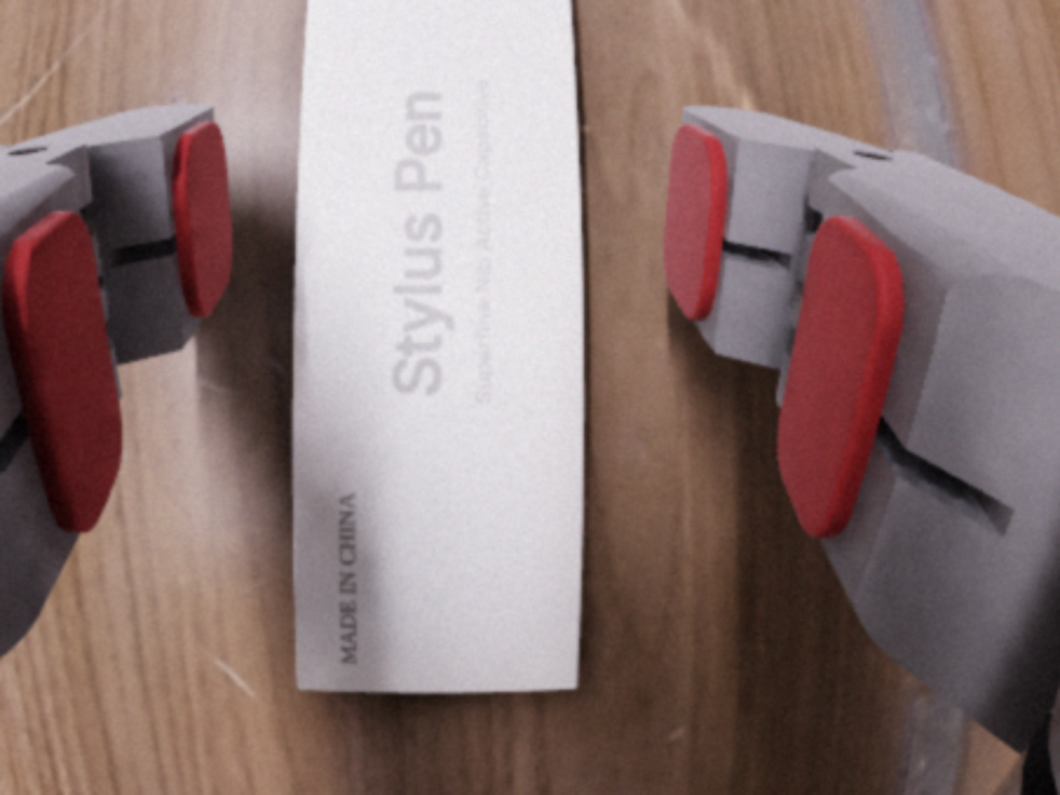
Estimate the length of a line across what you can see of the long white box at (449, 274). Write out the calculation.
Physical size ≈ 5.9 cm
Opposite edges: (295, 274), (583, 274)
Size in the image = 583 - 295 = 288 px
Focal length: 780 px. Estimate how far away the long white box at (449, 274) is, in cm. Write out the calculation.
Depth = focal length × physical size / size in the image = 780 × 5.9 / 288 = 16.0 cm
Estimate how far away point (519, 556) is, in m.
0.15
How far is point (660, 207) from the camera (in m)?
0.17
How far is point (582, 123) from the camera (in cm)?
17.6
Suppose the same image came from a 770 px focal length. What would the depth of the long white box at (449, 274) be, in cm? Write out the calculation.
Depth = focal length × physical size / size in the image = 770 × 5.9 / 288 = 15.8 cm
